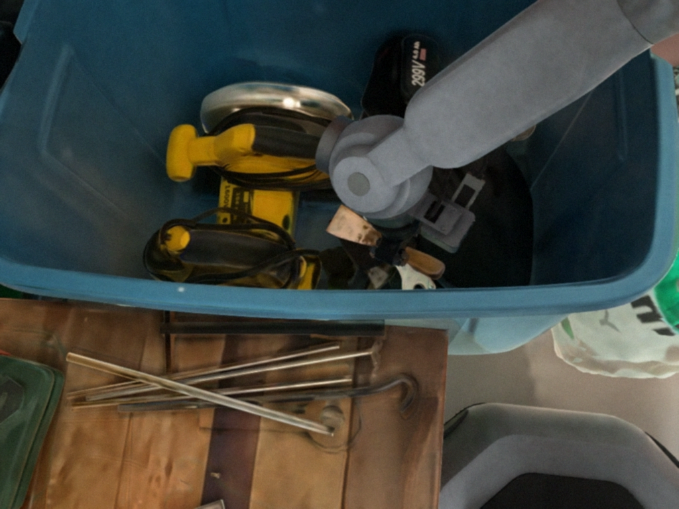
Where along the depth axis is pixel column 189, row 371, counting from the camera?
675 millimeters
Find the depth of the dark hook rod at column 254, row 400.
659 millimeters
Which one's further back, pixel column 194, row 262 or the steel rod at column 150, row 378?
Pixel column 194, row 262
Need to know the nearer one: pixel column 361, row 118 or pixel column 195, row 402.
Pixel column 195, row 402
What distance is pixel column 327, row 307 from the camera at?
560 millimeters
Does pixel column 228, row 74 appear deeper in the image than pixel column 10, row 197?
Yep
